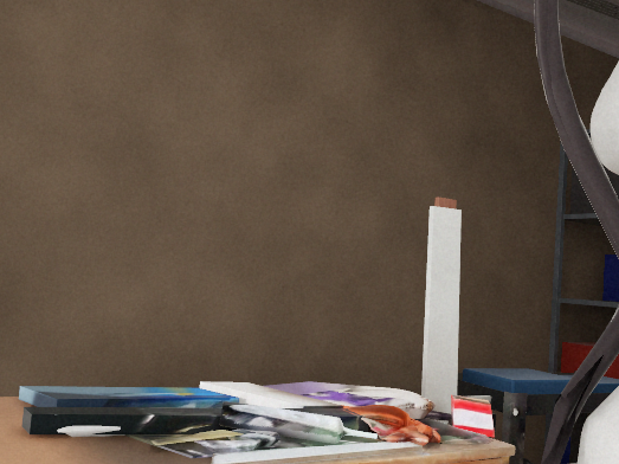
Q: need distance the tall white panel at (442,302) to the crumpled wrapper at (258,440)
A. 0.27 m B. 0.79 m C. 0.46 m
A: B. 0.79 m
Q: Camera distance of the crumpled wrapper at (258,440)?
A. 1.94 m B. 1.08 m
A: B. 1.08 m
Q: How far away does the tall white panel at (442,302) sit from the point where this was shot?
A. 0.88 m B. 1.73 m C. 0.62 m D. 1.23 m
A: B. 1.73 m
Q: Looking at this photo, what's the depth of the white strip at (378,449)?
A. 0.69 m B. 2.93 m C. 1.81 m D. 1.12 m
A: D. 1.12 m
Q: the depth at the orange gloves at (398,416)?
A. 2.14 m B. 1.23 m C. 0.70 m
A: B. 1.23 m
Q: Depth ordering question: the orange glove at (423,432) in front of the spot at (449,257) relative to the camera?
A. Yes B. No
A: A. Yes
